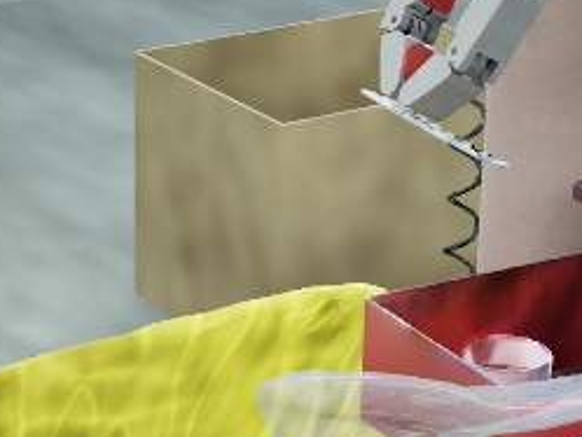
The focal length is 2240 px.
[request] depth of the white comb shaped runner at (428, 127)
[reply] 1.58 m.
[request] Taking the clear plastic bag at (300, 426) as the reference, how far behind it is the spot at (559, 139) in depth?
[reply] 0.72 m.
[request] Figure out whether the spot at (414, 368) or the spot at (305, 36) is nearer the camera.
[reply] The spot at (414, 368).
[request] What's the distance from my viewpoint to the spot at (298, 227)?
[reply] 3.02 m.
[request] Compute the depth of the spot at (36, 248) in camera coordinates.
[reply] 3.53 m.
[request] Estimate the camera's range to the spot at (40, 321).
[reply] 3.27 m.
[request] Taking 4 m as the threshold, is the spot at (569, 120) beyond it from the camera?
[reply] Nope.
